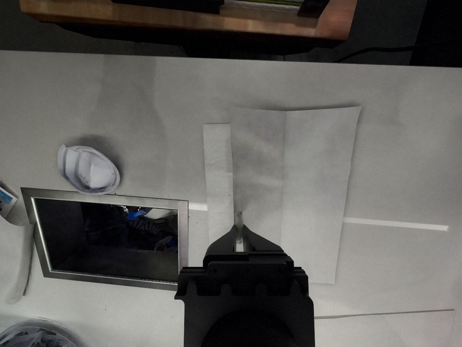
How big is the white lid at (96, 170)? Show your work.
Real span ≈ 9.5 cm
Edge pixels: (57, 167), (119, 173)
Span in the image = √((119 − 57)² + (173 − 167)²) = 62 px
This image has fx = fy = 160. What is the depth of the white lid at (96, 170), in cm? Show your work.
Distance from the camera = focal length × real span / span in the image = 160 × 9.5 / 62 = 24.5 cm
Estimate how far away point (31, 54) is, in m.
0.217
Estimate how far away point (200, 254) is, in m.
0.277
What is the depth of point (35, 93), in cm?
22.8
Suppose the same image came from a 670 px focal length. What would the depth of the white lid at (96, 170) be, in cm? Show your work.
Distance from the camera = focal length × real span / span in the image = 670 × 9.5 / 62 = 102.7 cm
